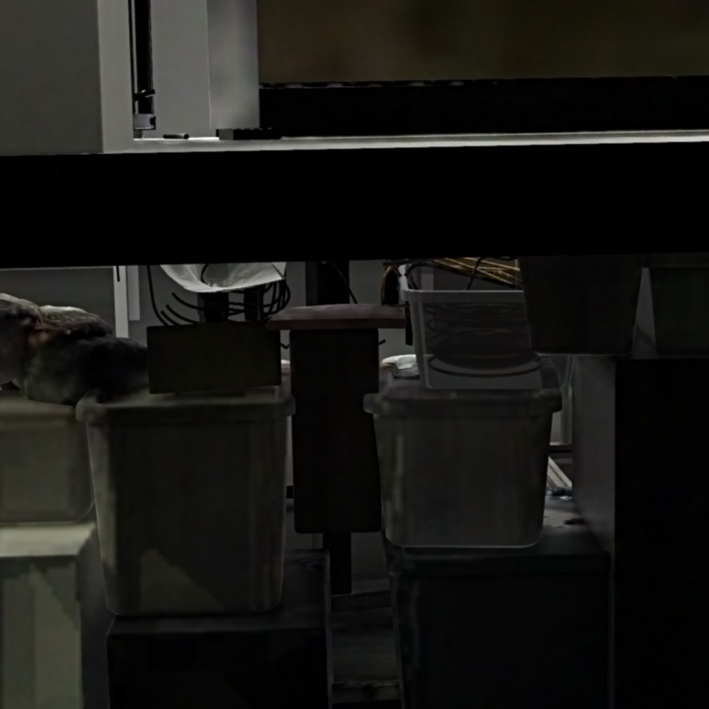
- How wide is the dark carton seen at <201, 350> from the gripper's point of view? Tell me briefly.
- My estimate is 0.10 m.
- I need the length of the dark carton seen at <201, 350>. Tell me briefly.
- 0.19 m end to end.
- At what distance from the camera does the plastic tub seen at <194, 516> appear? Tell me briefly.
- Depth: 2.16 m.
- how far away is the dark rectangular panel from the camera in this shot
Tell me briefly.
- Estimated at 2.19 m.
